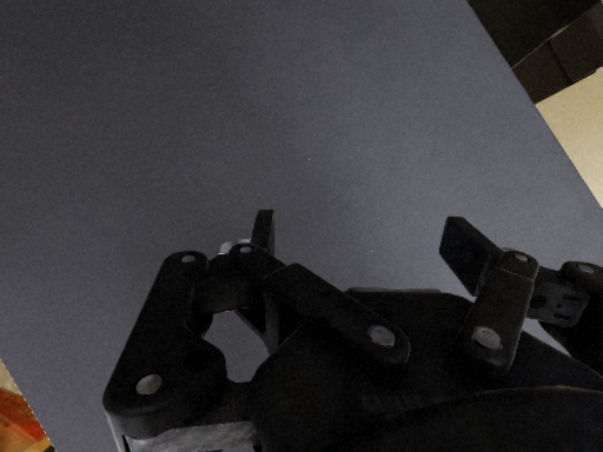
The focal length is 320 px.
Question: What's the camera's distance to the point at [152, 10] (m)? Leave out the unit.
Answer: 0.356

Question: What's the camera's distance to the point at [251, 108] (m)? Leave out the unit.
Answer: 0.348

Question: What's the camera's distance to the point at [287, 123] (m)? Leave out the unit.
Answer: 0.343

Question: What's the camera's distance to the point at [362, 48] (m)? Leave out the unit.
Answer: 0.328

